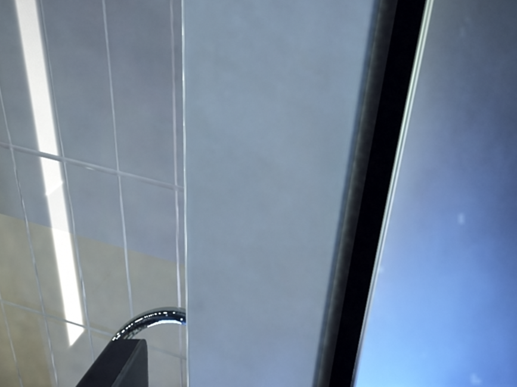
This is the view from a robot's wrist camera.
side offset from the gripper to point (272,303) = 0.021 meters to the left
EE-frame vertical error point (364,377) = 0.018 meters down
wrist-cam end effector alignment to point (210,260) = 0.036 meters to the left; 0.016 meters up
gripper line to point (272,303), vertical (wrist cam) = 0.005 meters up
